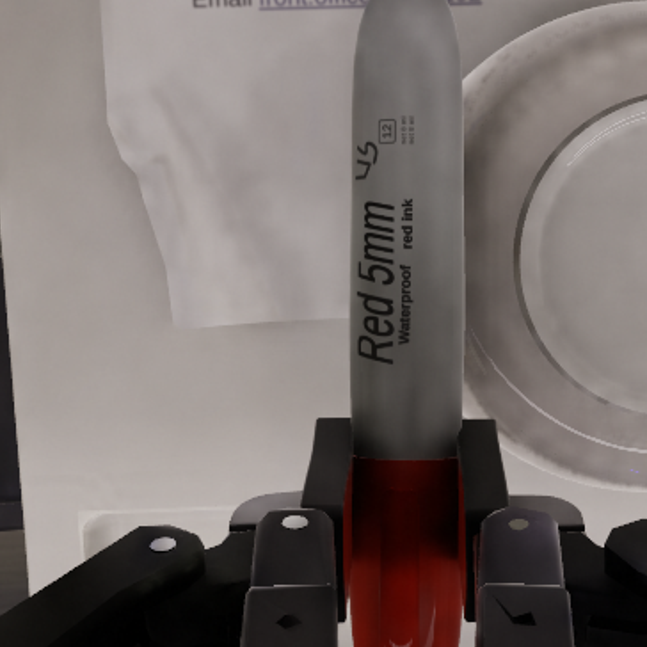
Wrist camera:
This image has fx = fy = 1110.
Q: Distance of the red marker at x=423, y=221 from the lens? I need it in cm. Just the number.
A: 19.6
Q: Looking at this photo, what's the depth of the surface at x=36, y=288? I need it in cm. Just the number.
A: 32.6
Q: camera to the surface at x=196, y=75 distance pls
I need it in cm. Just the number.
A: 31.6
Q: What's the z-distance of the surface at x=57, y=103 from the camera? I need it in cm. Just the number.
A: 32.0
Q: Estimate the camera's range to the surface at x=511, y=242. I need it in cm. Just the number.
A: 22.7
Q: What depth would a depth sensor at the camera report for the surface at x=582, y=399? I need it in cm. Just the number.
A: 23.0
Q: Depth of the surface at x=255, y=23 from the viewer? I need it in cm. Just the number.
A: 31.4
